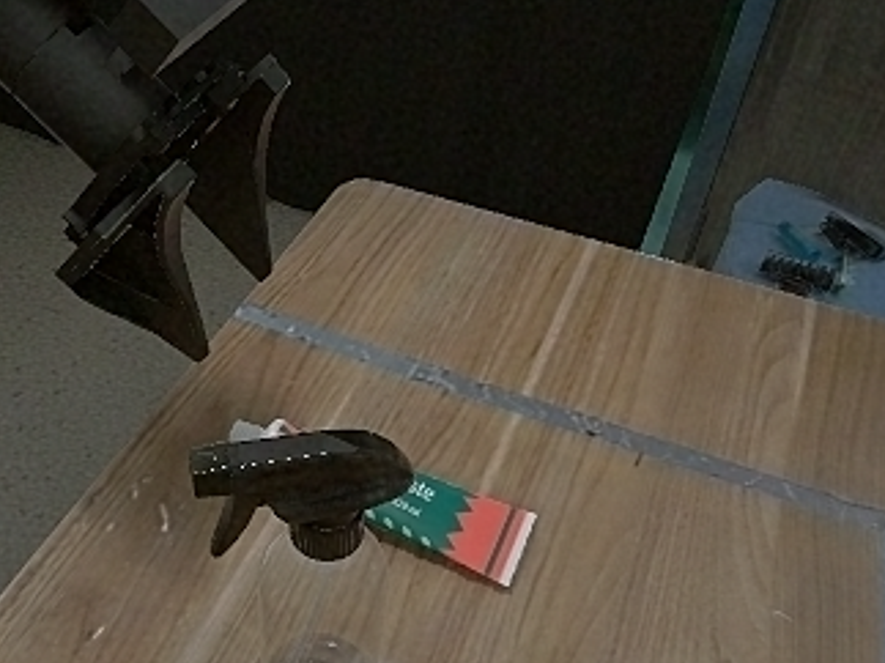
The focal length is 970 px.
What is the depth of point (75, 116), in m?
0.46
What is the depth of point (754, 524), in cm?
59.8
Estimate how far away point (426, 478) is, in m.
0.59
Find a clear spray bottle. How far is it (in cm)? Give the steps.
Location: (319, 612)
Edges: (260, 624), (383, 624)
Span in the image = 383 - 260 = 123 px
Physical span ≈ 5.6 cm
Depth = focal length * physical span / span in the image = 970 * 5.6 / 123 = 44.2 cm
